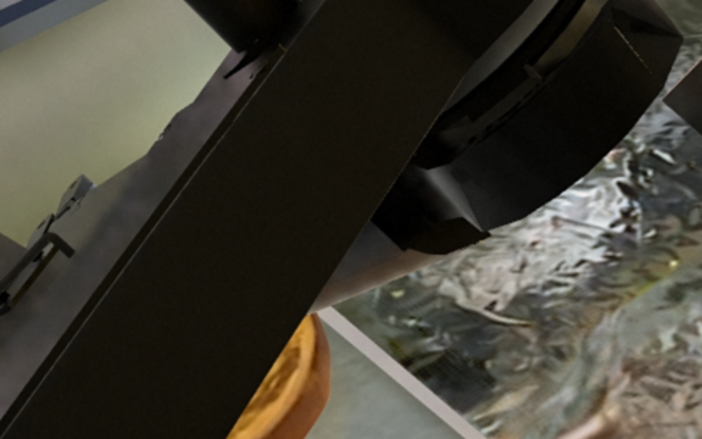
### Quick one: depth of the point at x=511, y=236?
Its depth is about 68.9 centimeters.

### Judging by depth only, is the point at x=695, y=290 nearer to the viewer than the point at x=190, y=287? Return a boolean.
False

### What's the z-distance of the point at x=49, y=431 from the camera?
Looks like 22.5 centimeters.

